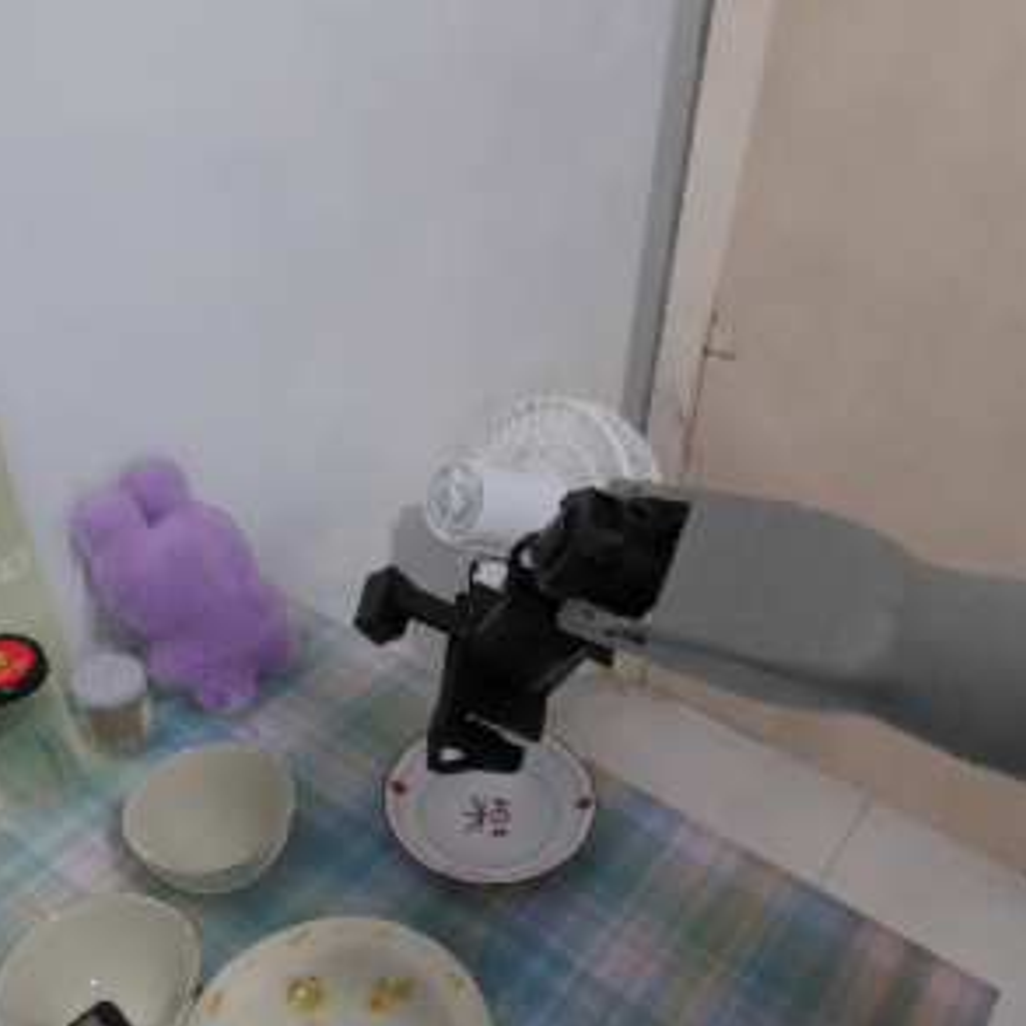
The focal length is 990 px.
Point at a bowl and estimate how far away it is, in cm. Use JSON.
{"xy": [183, 828], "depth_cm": 81.4}
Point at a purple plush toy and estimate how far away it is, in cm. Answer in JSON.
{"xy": [162, 572], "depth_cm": 87.3}
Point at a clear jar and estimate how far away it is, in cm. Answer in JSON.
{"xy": [19, 740], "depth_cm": 77.7}
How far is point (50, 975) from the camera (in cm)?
69.1
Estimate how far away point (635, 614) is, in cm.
55.8
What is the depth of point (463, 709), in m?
0.618
